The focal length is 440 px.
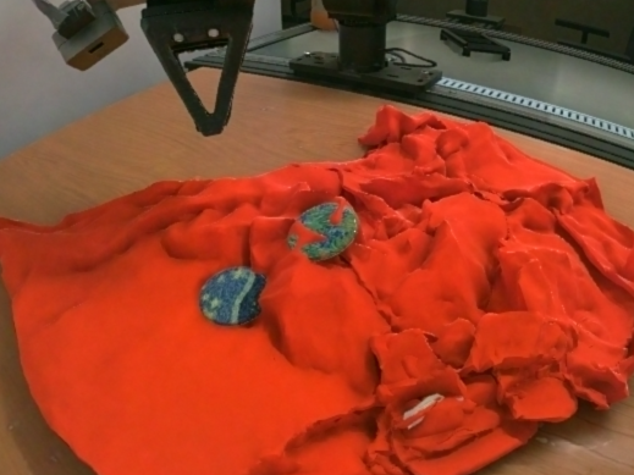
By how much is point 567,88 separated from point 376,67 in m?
0.320

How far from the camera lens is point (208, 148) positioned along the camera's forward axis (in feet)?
1.352

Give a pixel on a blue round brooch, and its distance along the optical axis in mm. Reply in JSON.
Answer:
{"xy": [235, 298], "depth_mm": 240}

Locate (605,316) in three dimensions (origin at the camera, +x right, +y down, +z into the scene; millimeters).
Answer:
(169, 48, 215)

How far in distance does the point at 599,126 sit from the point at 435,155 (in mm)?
291

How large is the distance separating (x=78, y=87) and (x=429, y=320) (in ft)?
1.894

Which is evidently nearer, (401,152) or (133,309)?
(133,309)

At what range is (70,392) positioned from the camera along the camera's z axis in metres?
0.164

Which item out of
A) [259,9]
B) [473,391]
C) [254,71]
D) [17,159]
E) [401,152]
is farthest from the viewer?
[259,9]

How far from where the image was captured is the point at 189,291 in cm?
24.5

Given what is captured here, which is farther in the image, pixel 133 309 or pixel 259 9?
pixel 259 9

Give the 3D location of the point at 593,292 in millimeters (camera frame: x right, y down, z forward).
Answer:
(170, 36, 231)

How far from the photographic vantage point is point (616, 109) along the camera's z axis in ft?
1.694

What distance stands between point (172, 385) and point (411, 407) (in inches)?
4.19

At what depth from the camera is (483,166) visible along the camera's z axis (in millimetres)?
346

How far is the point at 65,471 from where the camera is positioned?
0.163 meters

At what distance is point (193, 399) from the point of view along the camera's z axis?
0.179m

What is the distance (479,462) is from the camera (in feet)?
0.520

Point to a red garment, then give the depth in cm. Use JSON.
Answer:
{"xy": [326, 430], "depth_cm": 18.2}
